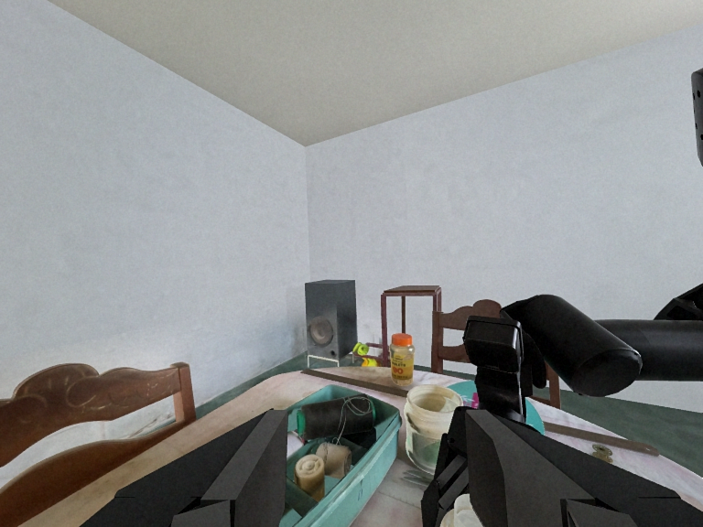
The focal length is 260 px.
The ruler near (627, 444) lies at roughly 38.5 centimetres from the camera.
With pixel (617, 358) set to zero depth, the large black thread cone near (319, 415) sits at 8.9 centimetres.
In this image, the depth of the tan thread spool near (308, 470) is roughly 30.4 centimetres.
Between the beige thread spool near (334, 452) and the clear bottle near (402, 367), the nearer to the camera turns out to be the beige thread spool.
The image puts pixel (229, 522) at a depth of 3.9 centimetres.
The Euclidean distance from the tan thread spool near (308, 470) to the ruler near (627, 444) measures 47.2 centimetres.
